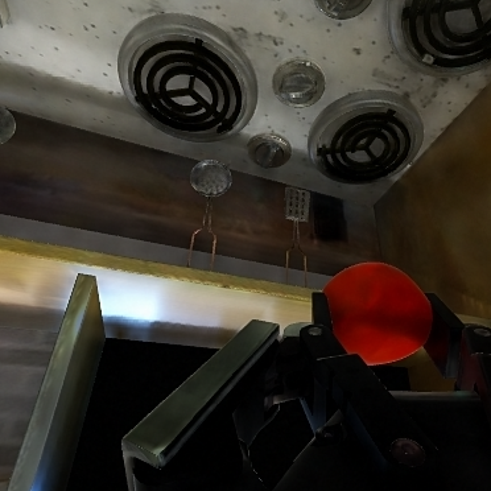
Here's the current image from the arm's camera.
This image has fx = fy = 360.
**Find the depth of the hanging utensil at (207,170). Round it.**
38 centimeters

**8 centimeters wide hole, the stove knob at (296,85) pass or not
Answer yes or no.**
yes

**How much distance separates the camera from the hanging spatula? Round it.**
40 centimeters

